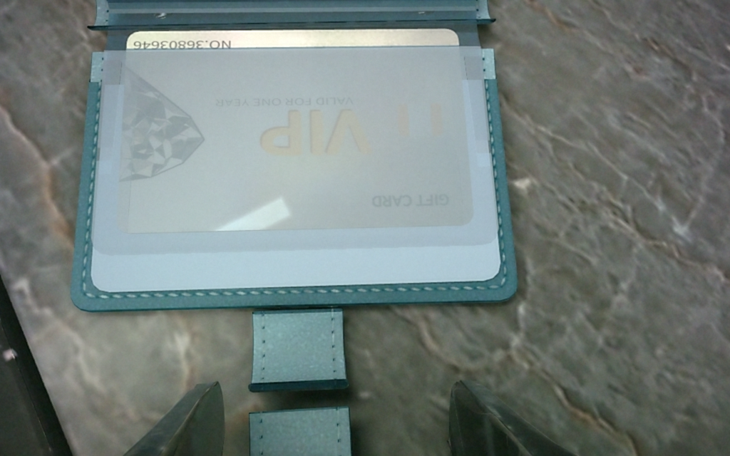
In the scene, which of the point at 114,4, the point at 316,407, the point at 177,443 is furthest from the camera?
the point at 114,4

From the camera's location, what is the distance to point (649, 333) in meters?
0.173

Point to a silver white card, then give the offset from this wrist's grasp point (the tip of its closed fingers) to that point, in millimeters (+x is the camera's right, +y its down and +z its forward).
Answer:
[185,37], offset (-40, -77, 45)

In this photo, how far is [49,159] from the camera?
0.588 ft

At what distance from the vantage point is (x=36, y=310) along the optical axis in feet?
0.550

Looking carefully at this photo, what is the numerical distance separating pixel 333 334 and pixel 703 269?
94mm

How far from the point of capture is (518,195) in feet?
0.599

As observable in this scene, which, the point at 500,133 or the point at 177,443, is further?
the point at 500,133

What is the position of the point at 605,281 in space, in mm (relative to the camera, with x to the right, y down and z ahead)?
(59, 13, 177)

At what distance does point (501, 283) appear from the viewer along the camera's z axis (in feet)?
0.563

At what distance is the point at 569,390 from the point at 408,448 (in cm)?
4.0

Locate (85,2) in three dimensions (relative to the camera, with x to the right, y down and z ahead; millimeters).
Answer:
(-76, -61, 194)

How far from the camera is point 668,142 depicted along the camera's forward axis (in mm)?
189

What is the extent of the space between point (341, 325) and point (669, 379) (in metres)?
0.079

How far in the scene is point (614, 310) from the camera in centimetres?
17.4

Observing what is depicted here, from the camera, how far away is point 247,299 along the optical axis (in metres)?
0.167

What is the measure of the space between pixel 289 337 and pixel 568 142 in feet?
0.289
